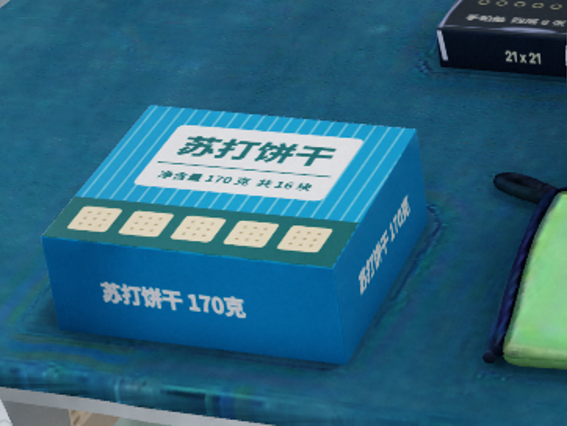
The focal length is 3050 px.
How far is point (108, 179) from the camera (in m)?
1.59
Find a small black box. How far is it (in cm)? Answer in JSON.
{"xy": [506, 33], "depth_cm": 174.4}
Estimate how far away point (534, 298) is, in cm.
152.3
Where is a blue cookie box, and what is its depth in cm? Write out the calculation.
Location: (301, 216)
Edge pixels: (56, 217), (411, 249)
Span in the image = √((411 - 56)² + (249 - 217)²) = 356 px
True span ≈ 18.5 cm
Depth = focal length · true span / span in the image = 3050 · 18.5 / 356 = 158.5 cm
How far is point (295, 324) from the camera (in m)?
1.52
